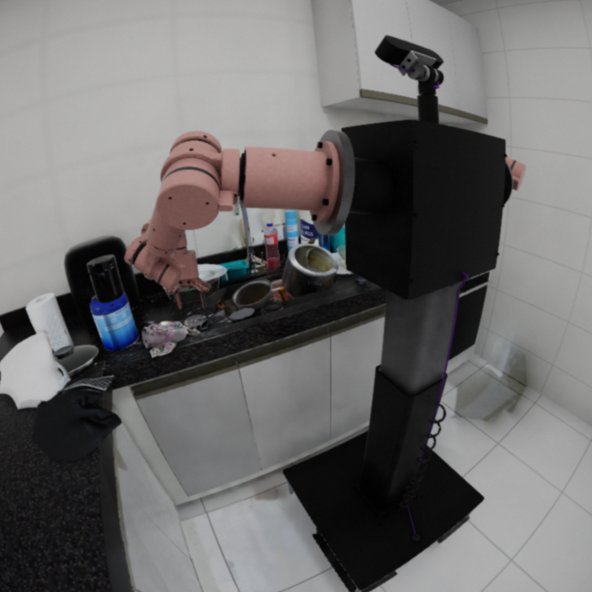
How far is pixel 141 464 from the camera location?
0.885m

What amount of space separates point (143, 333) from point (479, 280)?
1779 mm

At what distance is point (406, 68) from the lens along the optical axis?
17.45 inches

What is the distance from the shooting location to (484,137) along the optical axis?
0.446 meters

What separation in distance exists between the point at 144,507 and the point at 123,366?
431mm

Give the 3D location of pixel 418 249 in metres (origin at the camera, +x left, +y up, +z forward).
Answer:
(-0.189, 0.072, 0.454)

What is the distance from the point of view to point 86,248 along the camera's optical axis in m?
0.914

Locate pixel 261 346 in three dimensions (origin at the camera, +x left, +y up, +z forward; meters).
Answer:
(0.117, -0.173, 1.051)

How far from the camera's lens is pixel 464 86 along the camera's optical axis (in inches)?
53.16

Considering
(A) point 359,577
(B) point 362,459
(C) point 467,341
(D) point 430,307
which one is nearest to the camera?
(D) point 430,307

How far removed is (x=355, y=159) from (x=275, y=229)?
0.959 meters

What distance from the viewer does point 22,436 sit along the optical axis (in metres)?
0.493

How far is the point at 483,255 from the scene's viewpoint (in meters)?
0.551

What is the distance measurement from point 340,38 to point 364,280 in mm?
1109

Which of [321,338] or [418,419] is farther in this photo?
[321,338]

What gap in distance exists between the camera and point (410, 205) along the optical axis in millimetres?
424

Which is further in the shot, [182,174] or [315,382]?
[315,382]
